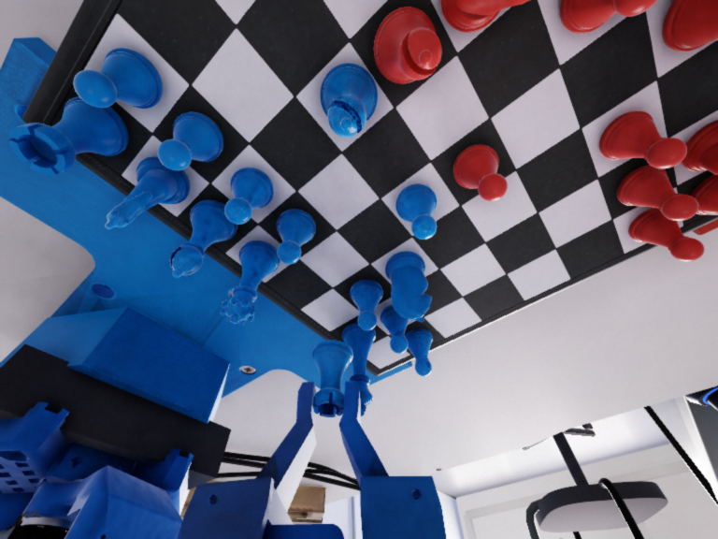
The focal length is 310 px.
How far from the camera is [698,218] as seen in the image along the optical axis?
0.401 feet

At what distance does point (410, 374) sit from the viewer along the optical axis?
216 mm

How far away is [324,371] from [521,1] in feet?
0.388

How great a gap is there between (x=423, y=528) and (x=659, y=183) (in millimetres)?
126

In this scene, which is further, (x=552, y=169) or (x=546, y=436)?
(x=546, y=436)

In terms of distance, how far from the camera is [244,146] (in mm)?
103

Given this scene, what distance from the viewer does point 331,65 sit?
8.9 centimetres

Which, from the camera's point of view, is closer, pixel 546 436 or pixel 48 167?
pixel 48 167

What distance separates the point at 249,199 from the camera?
0.100 m

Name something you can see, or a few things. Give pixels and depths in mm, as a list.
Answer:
- blue rook [333, 362]: 121 mm
- blue bishop [343, 93]: 81 mm
- red bishop [399, 35]: 76 mm

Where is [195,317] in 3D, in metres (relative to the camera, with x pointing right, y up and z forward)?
(-0.086, -0.025, 0.163)

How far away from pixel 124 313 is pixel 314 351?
10.3 centimetres

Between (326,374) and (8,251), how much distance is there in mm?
165

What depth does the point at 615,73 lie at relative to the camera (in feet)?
0.301

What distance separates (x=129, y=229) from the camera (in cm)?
13.0

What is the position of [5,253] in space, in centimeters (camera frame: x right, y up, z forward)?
(-17.0, 0.8, 14.9)

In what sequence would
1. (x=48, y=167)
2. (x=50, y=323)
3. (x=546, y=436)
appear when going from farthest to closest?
(x=546, y=436) > (x=50, y=323) > (x=48, y=167)

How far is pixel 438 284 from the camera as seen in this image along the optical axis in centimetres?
14.2
